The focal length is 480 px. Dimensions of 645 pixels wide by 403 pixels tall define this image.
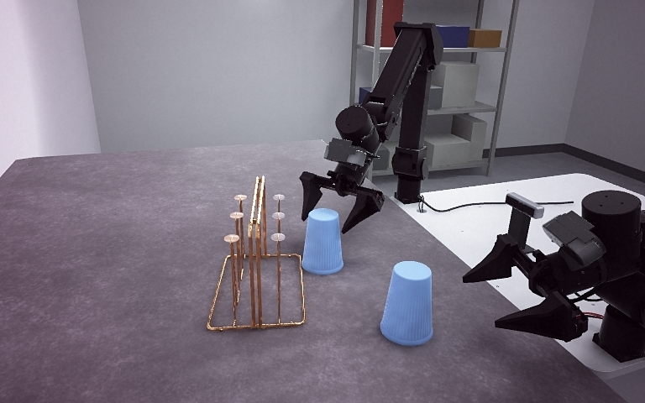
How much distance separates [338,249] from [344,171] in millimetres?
145

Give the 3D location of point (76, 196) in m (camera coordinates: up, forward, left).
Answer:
(0.012, 1.207, 0.616)

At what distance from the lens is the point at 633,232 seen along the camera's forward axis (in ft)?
1.932

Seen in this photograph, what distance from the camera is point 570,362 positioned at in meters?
0.678

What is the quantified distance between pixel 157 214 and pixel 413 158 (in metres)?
0.617

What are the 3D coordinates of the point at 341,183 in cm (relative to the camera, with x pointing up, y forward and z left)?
(3.4, 90.0, -3.5)

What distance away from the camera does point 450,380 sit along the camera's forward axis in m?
0.640

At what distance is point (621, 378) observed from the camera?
0.960 m

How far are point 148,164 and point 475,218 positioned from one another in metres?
0.952

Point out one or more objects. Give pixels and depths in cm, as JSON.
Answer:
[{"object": "gold wire cup rack", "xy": [261, 196], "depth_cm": 77.6}, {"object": "blue cup", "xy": [411, 280], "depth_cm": 67.6}]

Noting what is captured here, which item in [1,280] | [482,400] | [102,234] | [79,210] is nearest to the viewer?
[482,400]

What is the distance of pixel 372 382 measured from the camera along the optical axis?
63.4cm

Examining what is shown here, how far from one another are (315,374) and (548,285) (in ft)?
1.074

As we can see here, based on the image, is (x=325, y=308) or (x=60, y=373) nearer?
(x=60, y=373)

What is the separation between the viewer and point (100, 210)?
113.3cm

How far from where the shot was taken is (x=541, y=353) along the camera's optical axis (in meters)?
0.693

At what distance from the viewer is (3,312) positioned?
0.758 m

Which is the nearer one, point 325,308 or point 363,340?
point 363,340
